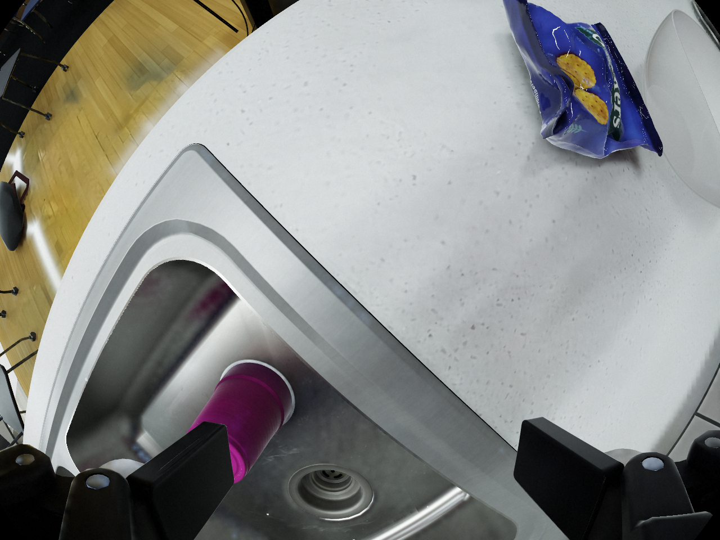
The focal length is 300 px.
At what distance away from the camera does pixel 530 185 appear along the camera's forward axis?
16.4 centimetres

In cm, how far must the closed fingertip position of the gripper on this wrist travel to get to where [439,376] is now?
9.8

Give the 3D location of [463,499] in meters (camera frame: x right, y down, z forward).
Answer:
(0.132, 0.294, 0.284)

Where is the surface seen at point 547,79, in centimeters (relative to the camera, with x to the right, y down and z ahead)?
(11.5, -11.6, 12.9)

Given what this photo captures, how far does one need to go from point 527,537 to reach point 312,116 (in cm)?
42.1

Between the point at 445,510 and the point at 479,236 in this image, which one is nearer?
the point at 479,236

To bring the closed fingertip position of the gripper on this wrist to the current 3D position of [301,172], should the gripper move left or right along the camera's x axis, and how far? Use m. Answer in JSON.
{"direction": "left", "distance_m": 0.039}

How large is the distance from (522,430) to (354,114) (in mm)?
177

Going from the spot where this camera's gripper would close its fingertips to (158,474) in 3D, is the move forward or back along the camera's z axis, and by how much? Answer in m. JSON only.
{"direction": "back", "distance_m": 0.044}

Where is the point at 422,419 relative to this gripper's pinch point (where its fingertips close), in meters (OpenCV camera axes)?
(0.034, 0.038, 0.084)

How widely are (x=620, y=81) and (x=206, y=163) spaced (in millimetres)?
335

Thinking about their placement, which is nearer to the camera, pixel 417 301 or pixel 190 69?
pixel 417 301

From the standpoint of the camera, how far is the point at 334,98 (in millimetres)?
163

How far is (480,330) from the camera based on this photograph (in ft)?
0.55

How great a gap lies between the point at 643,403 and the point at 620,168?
22.0cm

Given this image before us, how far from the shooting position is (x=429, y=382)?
0.546 ft

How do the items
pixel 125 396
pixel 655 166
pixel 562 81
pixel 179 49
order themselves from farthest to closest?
pixel 179 49 → pixel 125 396 → pixel 655 166 → pixel 562 81

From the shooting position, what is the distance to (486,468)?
168mm

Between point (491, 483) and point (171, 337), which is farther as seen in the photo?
point (171, 337)

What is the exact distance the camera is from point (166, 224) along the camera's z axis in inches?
6.44

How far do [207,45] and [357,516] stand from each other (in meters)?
1.73

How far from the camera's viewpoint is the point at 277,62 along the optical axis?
0.16 meters

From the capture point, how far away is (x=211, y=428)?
2.53 inches

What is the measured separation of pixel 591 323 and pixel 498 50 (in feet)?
0.69

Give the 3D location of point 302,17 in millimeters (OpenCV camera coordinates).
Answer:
(-42, -186, 160)

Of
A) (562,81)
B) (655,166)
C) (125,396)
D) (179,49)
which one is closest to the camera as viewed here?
(562,81)

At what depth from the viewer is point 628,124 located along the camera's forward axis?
5.77 inches
